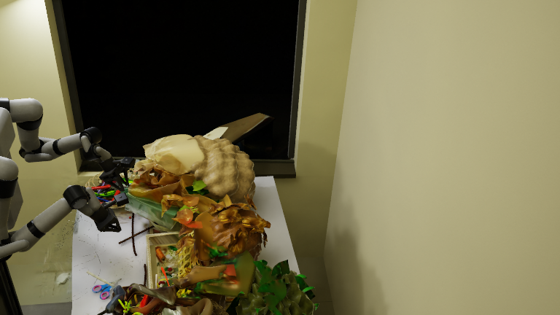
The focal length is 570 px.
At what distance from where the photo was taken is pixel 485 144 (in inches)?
48.52

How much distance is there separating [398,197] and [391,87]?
37.2 centimetres

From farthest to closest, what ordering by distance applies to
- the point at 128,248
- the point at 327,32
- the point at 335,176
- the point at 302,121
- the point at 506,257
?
1. the point at 335,176
2. the point at 302,121
3. the point at 327,32
4. the point at 128,248
5. the point at 506,257

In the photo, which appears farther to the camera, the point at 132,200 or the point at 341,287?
the point at 341,287

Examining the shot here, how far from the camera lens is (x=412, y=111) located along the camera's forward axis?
170.5 centimetres

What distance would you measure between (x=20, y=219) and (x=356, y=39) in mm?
1920

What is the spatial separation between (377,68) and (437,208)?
740mm

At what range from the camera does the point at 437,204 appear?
4.946ft

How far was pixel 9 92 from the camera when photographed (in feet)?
8.172

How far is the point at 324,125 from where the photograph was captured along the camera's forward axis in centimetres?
273.2

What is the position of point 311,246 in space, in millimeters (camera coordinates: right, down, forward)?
(179, 505, 3200)

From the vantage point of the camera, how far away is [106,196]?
2.486m

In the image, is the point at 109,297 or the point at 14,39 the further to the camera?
the point at 14,39

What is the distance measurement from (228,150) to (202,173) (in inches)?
6.88

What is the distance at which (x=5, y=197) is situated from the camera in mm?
1727

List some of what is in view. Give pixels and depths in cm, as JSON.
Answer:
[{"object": "gold artificial flowers", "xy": [232, 228], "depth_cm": 202.7}]

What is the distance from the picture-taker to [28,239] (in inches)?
71.36

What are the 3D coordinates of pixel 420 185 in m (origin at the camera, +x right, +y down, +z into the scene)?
(0.407, 0.081, 1.641)
